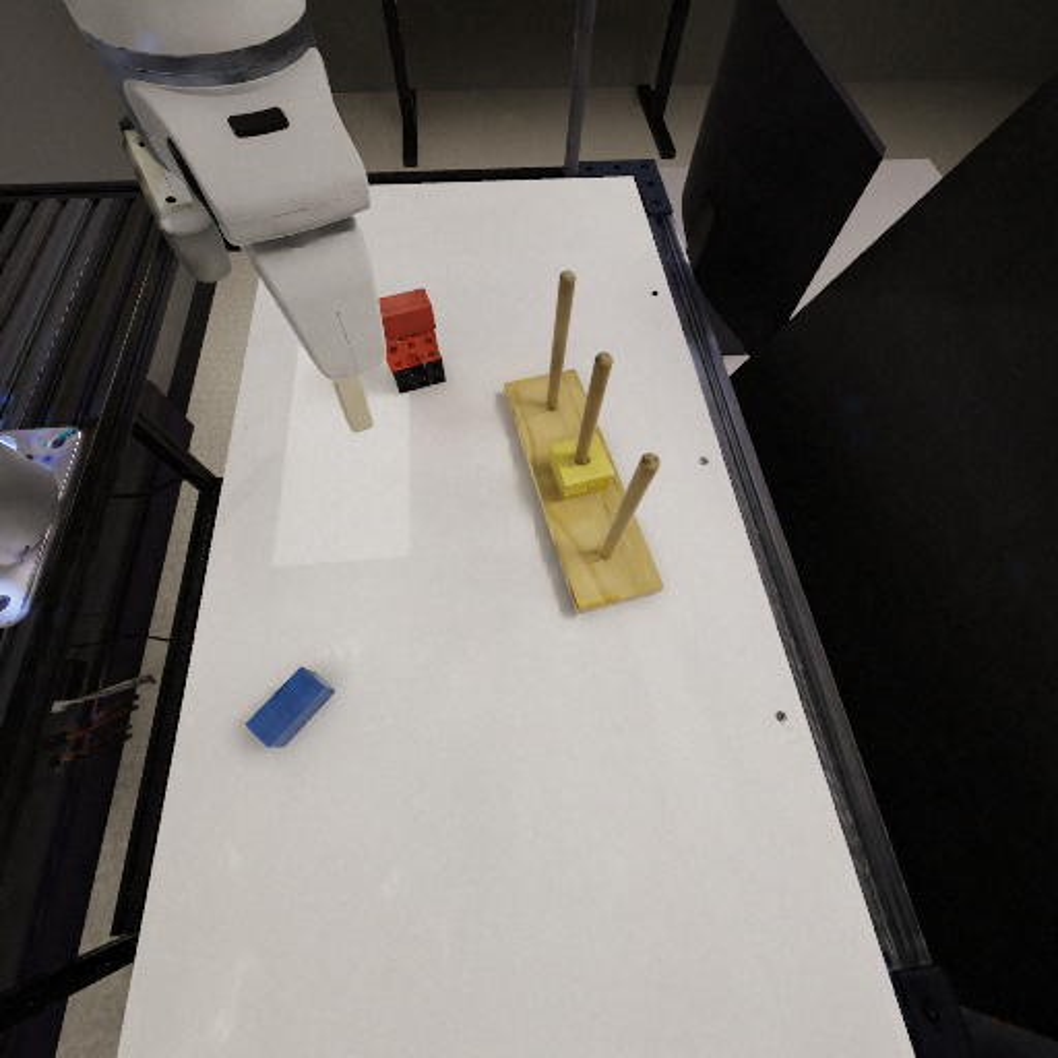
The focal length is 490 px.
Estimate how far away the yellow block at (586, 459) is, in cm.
49.0
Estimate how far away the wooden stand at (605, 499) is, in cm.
46.0
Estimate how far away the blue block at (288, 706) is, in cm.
41.0
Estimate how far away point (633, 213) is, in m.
0.72
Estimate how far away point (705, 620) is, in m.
0.47
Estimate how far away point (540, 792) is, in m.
0.40
